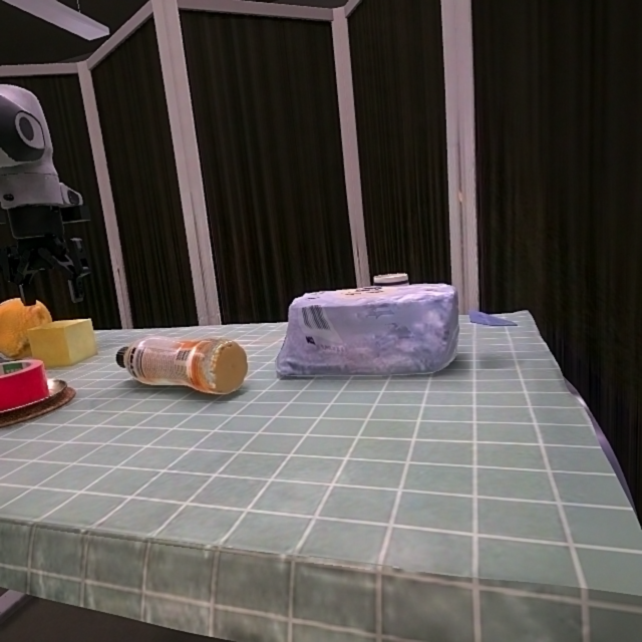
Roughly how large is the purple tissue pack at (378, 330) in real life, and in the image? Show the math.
Actual size ≈ 20.8 cm
Edges: (286, 334), (459, 327)
Size in the image = √((459 - 286)² + (334 - 327)²) = 173 px
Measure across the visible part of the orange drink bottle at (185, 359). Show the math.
Actual size ≈ 5.3 cm
Edges: (183, 385), (187, 341)
Size in the image = √((187 - 183)² + (385 - 341)²) = 44 px
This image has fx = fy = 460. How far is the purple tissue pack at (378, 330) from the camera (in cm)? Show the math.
Distance = focal length × actual size / size in the image = 460 × 20.8 / 173 = 55.3 cm
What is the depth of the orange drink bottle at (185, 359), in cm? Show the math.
Distance = focal length × actual size / size in the image = 460 × 5.3 / 44 = 55.4 cm
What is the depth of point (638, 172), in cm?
79.0
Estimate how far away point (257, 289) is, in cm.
129.4
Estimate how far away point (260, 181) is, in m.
1.256
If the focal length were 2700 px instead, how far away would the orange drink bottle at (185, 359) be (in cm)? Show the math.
Distance = focal length × actual size / size in the image = 2700 × 5.3 / 44 = 325.2 cm
